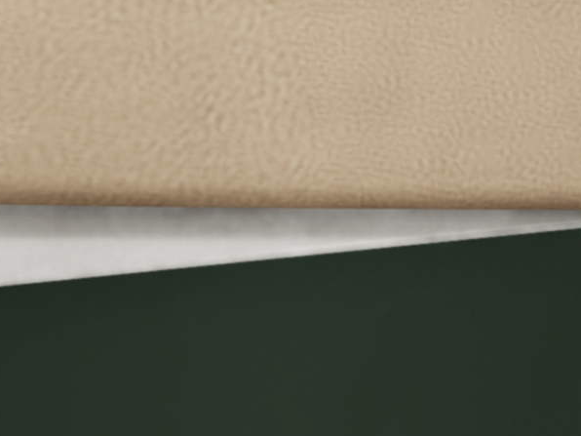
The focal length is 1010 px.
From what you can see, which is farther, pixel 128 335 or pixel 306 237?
pixel 128 335

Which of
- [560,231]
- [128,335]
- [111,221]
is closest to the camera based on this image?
[111,221]

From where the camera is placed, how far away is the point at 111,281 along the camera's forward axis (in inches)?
28.46

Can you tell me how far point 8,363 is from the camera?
0.706 meters

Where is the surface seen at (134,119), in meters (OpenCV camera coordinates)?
(-0.040, -0.025, 0.258)

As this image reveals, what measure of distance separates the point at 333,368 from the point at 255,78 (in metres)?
0.520

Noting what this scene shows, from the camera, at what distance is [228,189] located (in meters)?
0.264

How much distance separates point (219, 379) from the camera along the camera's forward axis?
743mm

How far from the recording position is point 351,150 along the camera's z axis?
27.2 cm

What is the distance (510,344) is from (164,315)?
27.6 centimetres

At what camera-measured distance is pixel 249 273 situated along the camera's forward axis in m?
0.747

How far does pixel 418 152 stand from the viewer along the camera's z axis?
27.6cm

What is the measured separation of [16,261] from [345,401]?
1.740 feet

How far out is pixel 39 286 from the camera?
71.1cm

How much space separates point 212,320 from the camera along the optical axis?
2.430ft

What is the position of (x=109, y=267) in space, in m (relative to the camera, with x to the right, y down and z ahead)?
(-0.048, 0.013, 0.270)

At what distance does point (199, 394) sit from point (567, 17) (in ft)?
1.662

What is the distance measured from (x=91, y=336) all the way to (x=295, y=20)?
0.490m

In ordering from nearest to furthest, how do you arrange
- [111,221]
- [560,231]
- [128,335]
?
[111,221], [128,335], [560,231]

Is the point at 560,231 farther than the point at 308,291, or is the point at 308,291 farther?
the point at 560,231

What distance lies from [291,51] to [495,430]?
59.0cm

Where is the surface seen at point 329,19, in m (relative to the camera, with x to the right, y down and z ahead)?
(0.010, -0.054, 0.275)
